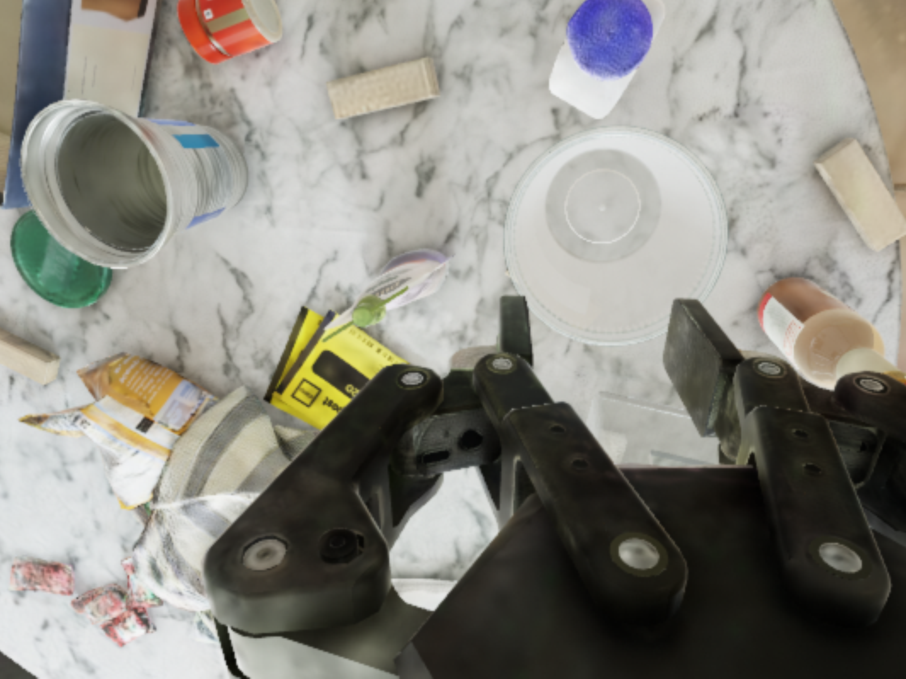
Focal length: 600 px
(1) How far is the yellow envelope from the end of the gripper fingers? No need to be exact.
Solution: About 39 cm
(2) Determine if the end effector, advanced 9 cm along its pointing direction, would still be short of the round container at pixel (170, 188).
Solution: Yes
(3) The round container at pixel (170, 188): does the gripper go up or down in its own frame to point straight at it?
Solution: Down
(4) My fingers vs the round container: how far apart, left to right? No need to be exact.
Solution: Left: 22 cm
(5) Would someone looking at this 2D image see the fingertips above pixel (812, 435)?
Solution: Yes
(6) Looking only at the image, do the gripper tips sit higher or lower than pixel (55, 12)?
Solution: Lower
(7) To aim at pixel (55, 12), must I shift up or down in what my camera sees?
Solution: Up
